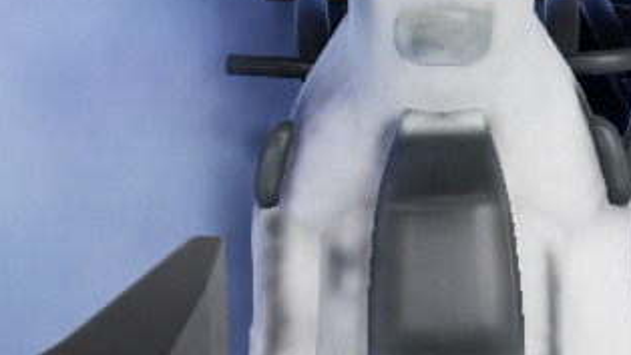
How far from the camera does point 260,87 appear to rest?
0.23 m

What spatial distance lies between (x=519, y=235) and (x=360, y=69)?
34 mm

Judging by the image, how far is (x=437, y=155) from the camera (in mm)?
167

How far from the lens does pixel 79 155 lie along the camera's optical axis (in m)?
0.22

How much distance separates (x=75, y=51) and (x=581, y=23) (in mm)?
101

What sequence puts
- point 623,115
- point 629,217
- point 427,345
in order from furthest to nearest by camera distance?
1. point 623,115
2. point 629,217
3. point 427,345

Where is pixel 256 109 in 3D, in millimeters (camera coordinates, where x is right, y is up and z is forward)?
(-11, 12, 229)

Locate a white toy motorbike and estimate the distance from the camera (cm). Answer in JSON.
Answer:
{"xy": [429, 327], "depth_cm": 16.7}

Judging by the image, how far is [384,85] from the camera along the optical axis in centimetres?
16.3

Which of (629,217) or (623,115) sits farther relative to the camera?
(623,115)

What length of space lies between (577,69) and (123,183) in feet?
0.26

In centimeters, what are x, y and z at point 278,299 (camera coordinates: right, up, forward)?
(-0.5, -1.8, 18.6)

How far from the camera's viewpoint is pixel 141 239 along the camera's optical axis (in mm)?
221

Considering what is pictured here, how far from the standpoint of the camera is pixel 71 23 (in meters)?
0.22

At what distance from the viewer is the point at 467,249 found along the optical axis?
6.74 inches

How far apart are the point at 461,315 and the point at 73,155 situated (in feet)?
0.27

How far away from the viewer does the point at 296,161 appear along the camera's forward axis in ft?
0.62
